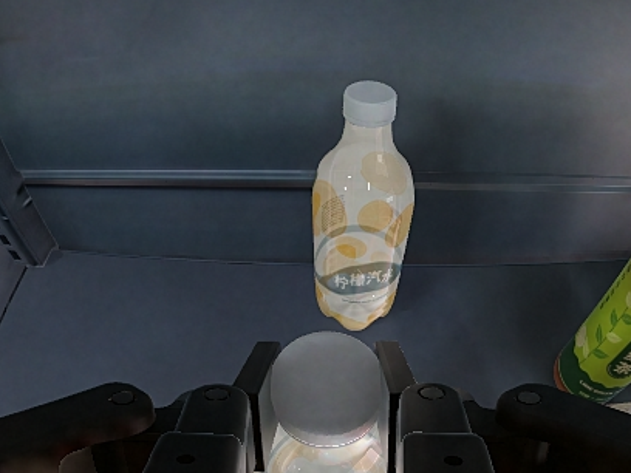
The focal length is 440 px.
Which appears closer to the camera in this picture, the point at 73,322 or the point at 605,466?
the point at 605,466

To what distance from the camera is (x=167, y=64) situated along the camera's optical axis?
0.904ft

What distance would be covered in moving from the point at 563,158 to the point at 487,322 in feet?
0.514

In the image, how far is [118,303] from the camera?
38.4 cm

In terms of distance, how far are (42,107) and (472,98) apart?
34.0 centimetres

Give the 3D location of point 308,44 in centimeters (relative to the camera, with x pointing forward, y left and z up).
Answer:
(26.2, 0.5, 12.3)

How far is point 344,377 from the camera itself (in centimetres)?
10.6

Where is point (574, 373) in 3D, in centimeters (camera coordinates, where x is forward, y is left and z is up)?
(28.3, -19.5, -11.0)

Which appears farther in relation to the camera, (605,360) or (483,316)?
(483,316)

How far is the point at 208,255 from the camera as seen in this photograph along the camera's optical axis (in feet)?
1.418

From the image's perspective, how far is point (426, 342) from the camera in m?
0.354

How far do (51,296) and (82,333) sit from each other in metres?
0.064

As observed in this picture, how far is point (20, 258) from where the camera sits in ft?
1.323

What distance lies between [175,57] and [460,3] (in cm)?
19.2

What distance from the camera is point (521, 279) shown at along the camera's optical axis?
393 mm

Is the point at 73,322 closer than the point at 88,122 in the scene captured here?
No

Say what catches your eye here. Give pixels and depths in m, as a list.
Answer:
- lemon drink bottle (371, 248): 0.275 m
- tea bottle (603, 365): 0.252 m

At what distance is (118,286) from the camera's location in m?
0.397
